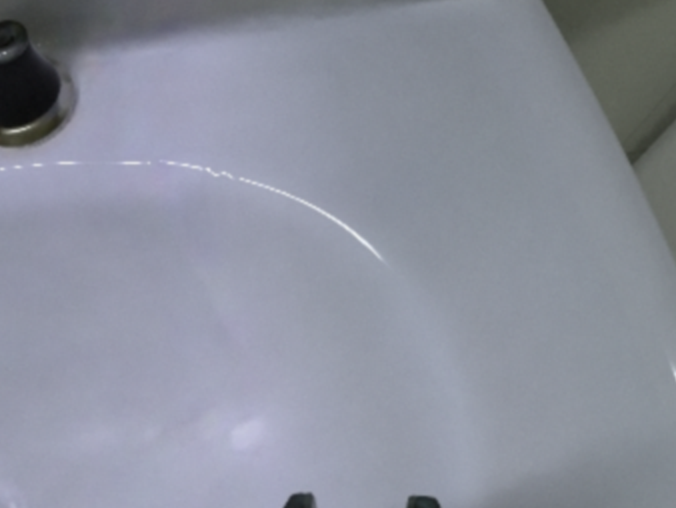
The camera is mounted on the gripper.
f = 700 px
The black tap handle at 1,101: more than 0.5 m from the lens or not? no
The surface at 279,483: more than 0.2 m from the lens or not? yes
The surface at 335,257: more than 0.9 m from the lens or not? no
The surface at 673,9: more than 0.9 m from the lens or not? no
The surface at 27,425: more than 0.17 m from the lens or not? yes
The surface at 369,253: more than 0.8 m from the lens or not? no
